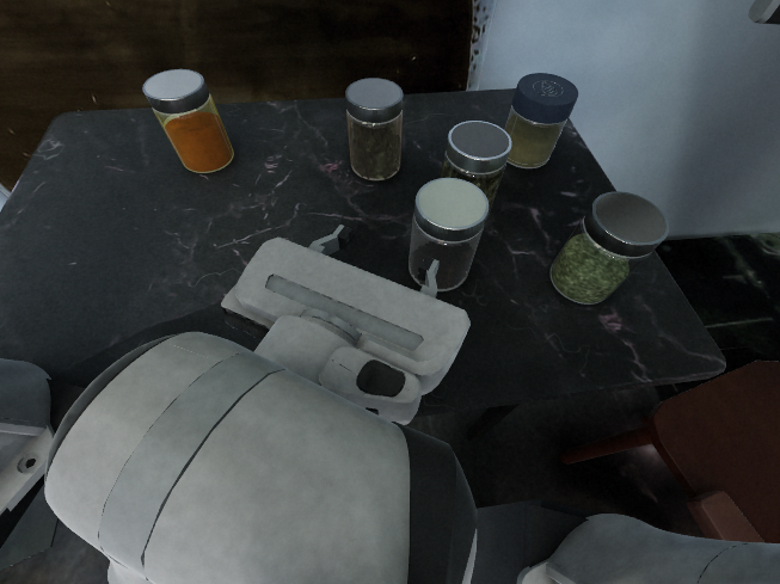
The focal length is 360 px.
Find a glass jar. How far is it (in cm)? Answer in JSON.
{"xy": [591, 281], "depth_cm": 41.4}
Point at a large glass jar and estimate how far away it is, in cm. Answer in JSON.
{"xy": [368, 148], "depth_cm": 51.3}
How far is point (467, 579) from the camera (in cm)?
13.0
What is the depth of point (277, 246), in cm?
32.5
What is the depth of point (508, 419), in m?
1.089
